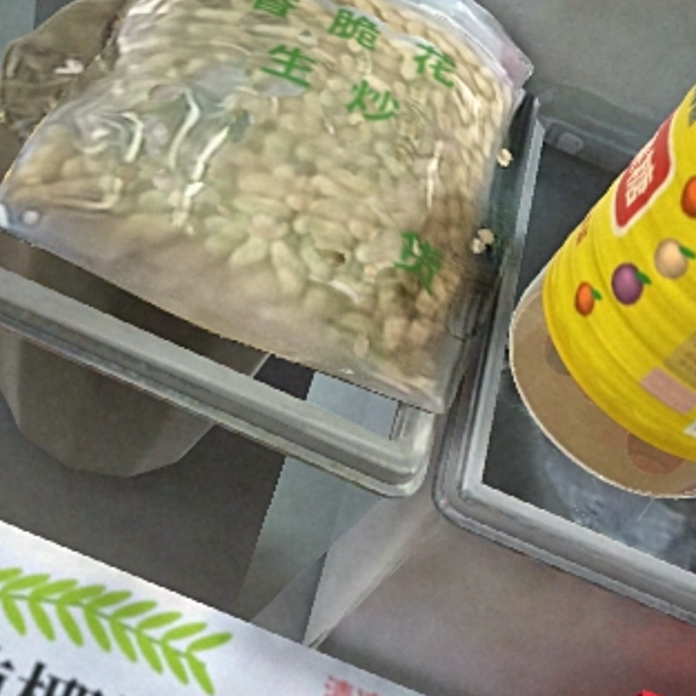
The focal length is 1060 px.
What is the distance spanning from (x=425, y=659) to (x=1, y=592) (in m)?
0.248

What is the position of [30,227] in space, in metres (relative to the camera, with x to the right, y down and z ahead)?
(-0.140, -0.053, 0.453)

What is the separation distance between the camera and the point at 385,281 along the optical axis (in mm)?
487

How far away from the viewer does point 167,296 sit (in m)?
0.462

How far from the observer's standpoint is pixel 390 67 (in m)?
0.556

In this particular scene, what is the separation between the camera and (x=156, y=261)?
0.462 m

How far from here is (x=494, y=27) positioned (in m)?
0.622

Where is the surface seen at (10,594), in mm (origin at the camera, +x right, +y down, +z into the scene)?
(-192, 140, 582)

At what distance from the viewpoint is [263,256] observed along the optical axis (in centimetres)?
46.9

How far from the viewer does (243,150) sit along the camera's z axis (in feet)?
1.625

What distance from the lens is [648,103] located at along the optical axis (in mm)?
648

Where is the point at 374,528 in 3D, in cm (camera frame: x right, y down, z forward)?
(1.4, 10.4, 61.8)

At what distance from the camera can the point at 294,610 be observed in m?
0.714
